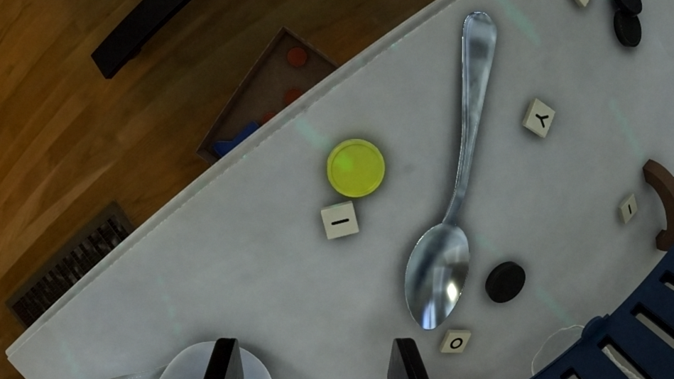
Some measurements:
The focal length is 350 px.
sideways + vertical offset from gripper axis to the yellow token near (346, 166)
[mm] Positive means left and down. [-18, -40]
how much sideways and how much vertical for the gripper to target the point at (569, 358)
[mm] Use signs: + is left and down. [-181, +88]
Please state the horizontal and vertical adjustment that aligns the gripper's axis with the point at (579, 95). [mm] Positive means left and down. [-185, -89]
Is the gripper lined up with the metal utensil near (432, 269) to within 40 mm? No
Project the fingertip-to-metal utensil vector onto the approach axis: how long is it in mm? 106
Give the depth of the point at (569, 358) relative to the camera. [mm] 174
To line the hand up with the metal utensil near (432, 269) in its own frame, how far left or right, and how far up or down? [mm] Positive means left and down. [-77, +29]
